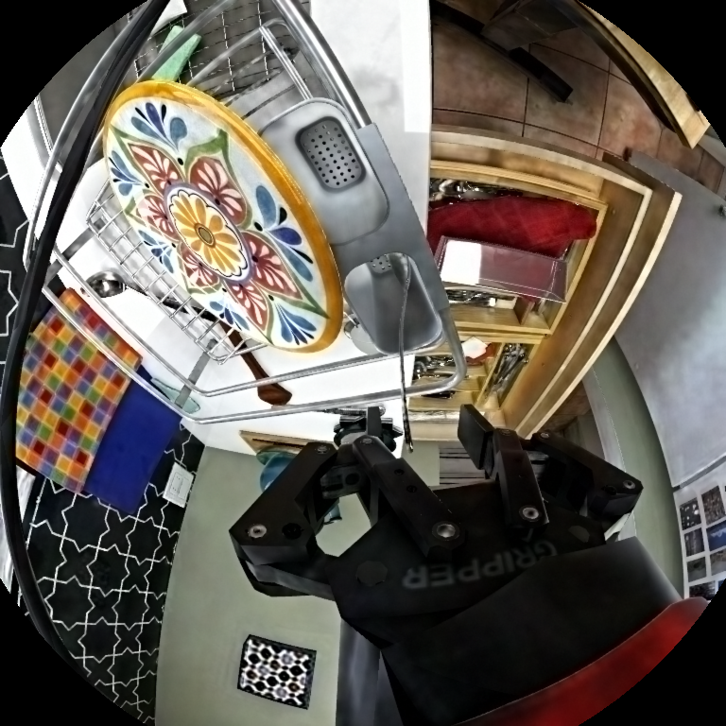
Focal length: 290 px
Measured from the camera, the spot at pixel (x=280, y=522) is 69 mm away.
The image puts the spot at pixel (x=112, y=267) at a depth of 307 mm.
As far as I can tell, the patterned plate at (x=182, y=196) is 156 mm from the camera.
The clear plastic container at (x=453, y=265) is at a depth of 380 mm.
